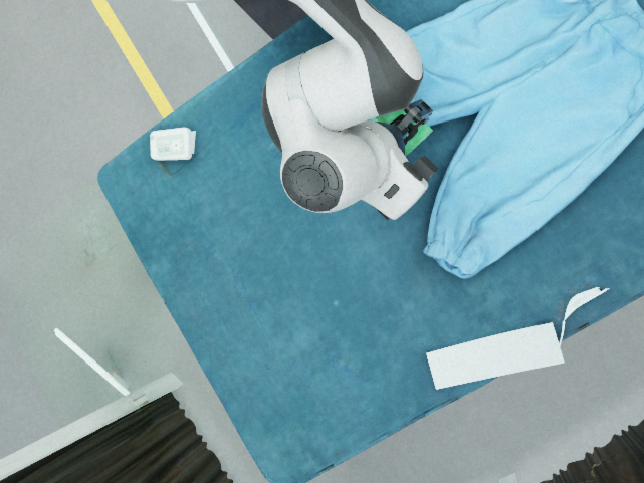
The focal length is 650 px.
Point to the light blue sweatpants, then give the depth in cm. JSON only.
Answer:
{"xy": [579, 40], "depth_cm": 101.1}

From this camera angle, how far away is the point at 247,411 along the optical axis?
46.25 inches

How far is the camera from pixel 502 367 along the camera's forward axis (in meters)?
1.08

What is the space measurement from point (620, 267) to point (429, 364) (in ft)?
1.10

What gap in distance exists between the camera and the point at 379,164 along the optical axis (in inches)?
30.09

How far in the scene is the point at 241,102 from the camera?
3.836ft

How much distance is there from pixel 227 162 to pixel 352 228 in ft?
0.85

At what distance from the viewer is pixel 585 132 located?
103.6 cm

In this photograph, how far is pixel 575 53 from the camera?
100.9 centimetres

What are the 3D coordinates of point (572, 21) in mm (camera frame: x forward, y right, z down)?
(1019, 388, -342)

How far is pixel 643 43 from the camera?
3.260ft

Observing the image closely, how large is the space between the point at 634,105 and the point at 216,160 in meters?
0.70

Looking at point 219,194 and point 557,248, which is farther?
point 219,194

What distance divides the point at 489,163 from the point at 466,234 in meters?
0.12

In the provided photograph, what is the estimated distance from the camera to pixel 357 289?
44.46 inches

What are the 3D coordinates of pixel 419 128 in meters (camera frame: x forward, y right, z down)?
(0.957, 0.143, -0.167)

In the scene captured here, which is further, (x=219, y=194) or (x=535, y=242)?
(x=219, y=194)

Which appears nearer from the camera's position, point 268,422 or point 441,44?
point 441,44

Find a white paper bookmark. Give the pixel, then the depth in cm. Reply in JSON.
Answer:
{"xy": [518, 355], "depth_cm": 107.1}

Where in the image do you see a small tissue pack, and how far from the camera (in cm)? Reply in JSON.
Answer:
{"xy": [160, 146], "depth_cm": 118.1}
